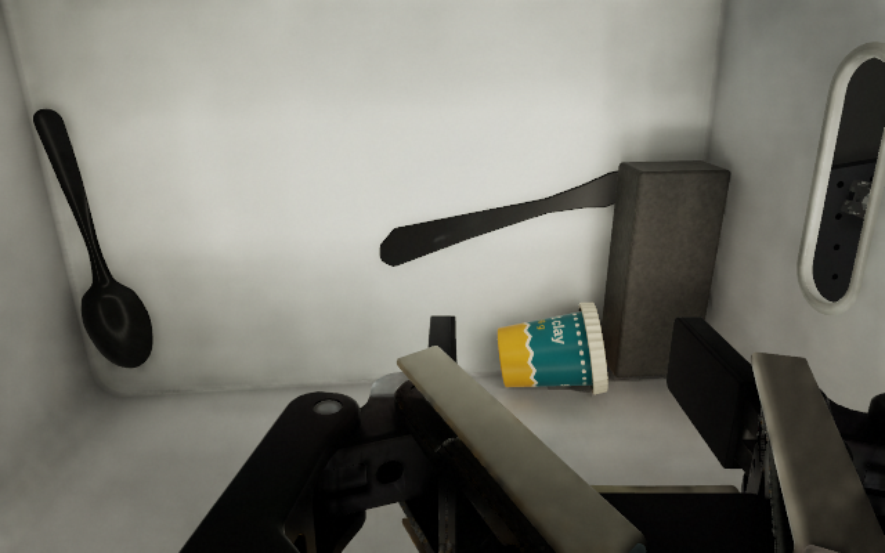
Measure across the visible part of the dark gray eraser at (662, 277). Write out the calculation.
Physical size ≈ 12.3 cm
Opposite edges: (652, 375), (675, 160)
Size in pixels = √((675 - 652)² + (375 - 160)²) = 216 px
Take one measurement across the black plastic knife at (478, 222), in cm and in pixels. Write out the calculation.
Physical size ≈ 14.0 cm
Opposite edges: (379, 251), (616, 184)
Size in pixels = √((616 - 379)² + (251 - 184)²) = 246 px
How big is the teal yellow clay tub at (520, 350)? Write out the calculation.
Physical size ≈ 4.9 cm
Opposite edges: (500, 361), (588, 349)
Size in pixels = √((588 - 500)² + (361 - 349)²) = 89 px
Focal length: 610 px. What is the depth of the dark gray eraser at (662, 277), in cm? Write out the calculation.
Depth = focal length · physical size / size in pixels = 610 · 12.3 / 216 = 34.7 cm
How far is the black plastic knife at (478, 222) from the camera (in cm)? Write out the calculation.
Depth = focal length · physical size / size in pixels = 610 · 14.0 / 246 = 34.7 cm
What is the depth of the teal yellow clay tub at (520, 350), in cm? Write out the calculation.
Depth = focal length · physical size / size in pixels = 610 · 4.9 / 89 = 33.6 cm
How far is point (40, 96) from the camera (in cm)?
30.5
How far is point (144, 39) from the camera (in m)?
0.300
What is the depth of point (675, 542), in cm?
8.5
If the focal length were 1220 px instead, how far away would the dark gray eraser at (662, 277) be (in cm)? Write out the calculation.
Depth = focal length · physical size / size in pixels = 1220 · 12.3 / 216 = 69.5 cm
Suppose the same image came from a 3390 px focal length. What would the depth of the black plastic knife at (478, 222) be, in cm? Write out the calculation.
Depth = focal length · physical size / size in pixels = 3390 · 14.0 / 246 = 192.9 cm
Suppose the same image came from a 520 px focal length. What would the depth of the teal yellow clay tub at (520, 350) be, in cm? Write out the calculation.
Depth = focal length · physical size / size in pixels = 520 · 4.9 / 89 = 28.6 cm
